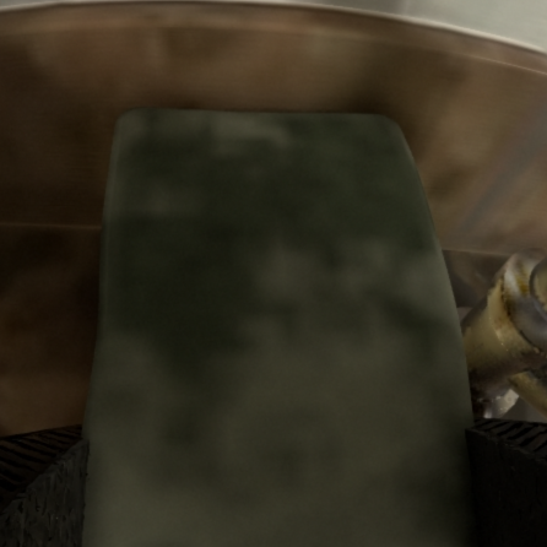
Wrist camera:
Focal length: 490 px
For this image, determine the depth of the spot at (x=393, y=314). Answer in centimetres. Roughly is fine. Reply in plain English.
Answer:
The camera is separated from the spot at (x=393, y=314) by 9 centimeters.
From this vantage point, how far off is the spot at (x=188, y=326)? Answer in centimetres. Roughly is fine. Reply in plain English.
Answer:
The distance from the camera to the spot at (x=188, y=326) is 8 centimeters.
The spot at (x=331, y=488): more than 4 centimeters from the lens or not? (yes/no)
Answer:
Yes
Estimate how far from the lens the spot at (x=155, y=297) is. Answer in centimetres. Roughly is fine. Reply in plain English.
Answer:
The spot at (x=155, y=297) has a depth from the camera of 8 centimeters.
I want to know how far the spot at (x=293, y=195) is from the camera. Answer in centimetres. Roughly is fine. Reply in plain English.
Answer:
Relative to the camera, the spot at (x=293, y=195) sits at a depth of 10 centimeters.
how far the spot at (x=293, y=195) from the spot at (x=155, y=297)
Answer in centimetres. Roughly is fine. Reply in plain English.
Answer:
The actual distance between the spot at (x=293, y=195) and the spot at (x=155, y=297) is close to 4 centimeters.
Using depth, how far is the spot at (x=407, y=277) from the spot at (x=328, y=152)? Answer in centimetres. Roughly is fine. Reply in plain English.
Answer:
Going straight from the spot at (x=407, y=277) to the spot at (x=328, y=152) covers 3 centimeters.
